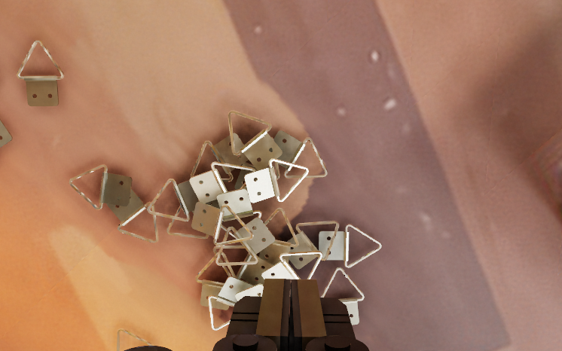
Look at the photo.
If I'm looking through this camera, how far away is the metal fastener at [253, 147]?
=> The camera sees the metal fastener at [253, 147] at a depth of 27.1 cm.
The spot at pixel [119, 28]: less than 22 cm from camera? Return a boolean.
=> false
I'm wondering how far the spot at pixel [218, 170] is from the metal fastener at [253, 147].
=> The actual distance between the metal fastener at [253, 147] and the spot at pixel [218, 170] is close to 2.3 cm.
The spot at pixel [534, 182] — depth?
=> The camera depth at the spot at pixel [534, 182] is 27.9 cm.
